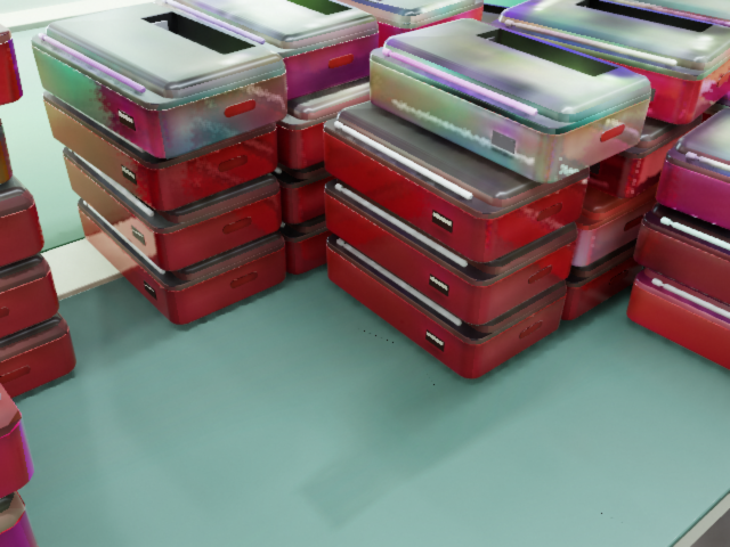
what depth is the radio located at x=456, y=68 at
In millimeters, please.
337 millimetres.
what depth is the point at x=374, y=285 at
In millimeters, please.
392 millimetres.
what depth is the point at x=6, y=511 at
In millimeters, please.
223 millimetres.
what depth is the point at x=61, y=454 at
In millimeters, please.
324 millimetres.
what depth is the point at x=548, y=293 at
In millimeters, please.
374 millimetres.
